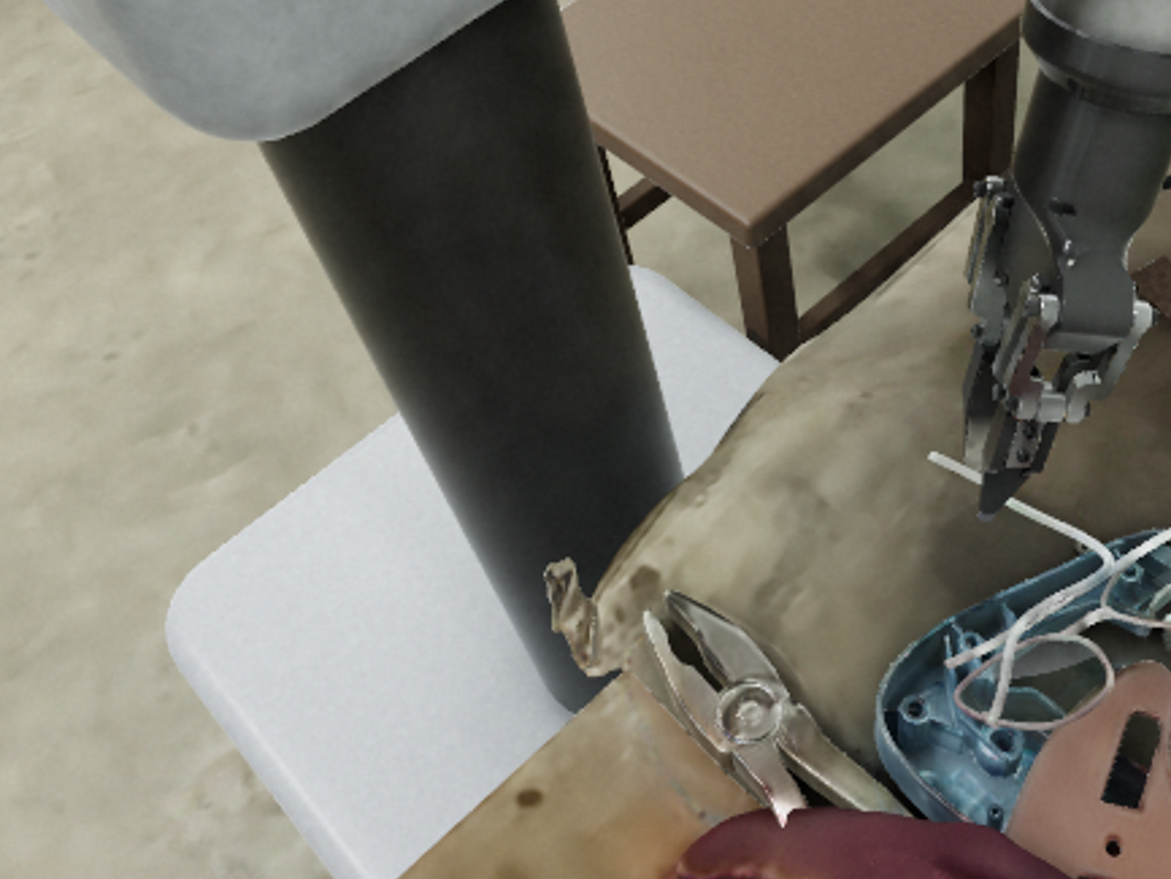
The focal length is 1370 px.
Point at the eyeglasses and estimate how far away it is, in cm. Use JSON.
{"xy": [1061, 691], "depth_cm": 52.0}
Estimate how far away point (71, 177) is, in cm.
172.1
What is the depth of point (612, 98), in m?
1.12
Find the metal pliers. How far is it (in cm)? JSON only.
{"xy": [782, 731], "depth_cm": 54.4}
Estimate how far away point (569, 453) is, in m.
0.65
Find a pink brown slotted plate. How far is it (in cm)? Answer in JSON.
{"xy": [1077, 842], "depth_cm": 49.0}
